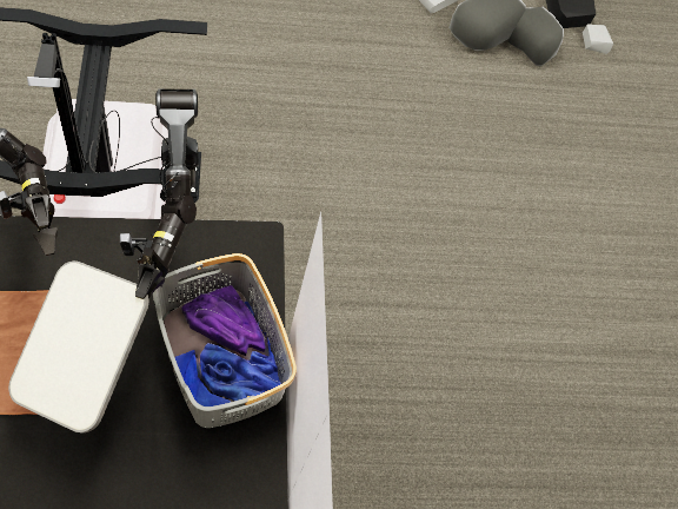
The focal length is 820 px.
Distance of the purple towel near column 217, row 310 from the lens? (in feet) Reply in plain English.
Answer: That's 6.8 feet.
What is the Euclidean distance between the grey laundry basket near column 241, row 269 and the blue towel near column 256, row 379? (in feet) Reply in plain English.
Answer: ~0.9 feet
Is the box lid near column 72, row 383 more than 3 feet from where the picture was taken?
Answer: Yes.
which one closer to camera, the blue towel near column 256, row 379 or the spot at pixel column 367, row 409? Reply in plain English.
Answer: It looks like the blue towel near column 256, row 379 is nearer.
I'm wondering how far the box lid near column 72, row 383 is from the spot at pixel column 433, row 153. (in feet) Reply in plain English.
Answer: Around 6.8 feet, point to point.
What's the distance from my viewpoint to the grey laundry basket near column 241, row 269? (in feet) Reply in plain English.
Answer: The grey laundry basket near column 241, row 269 sits about 6.8 feet away.
How far does the camera sit from the spot at pixel column 173, row 387? (in feet) Reply in plain English.
Answer: The depth is 6.7 feet.
So how far away from us is the spot at pixel column 473, row 196 in this picture? (in feet) Reply in plain English.
Answer: It's 11.1 feet away.
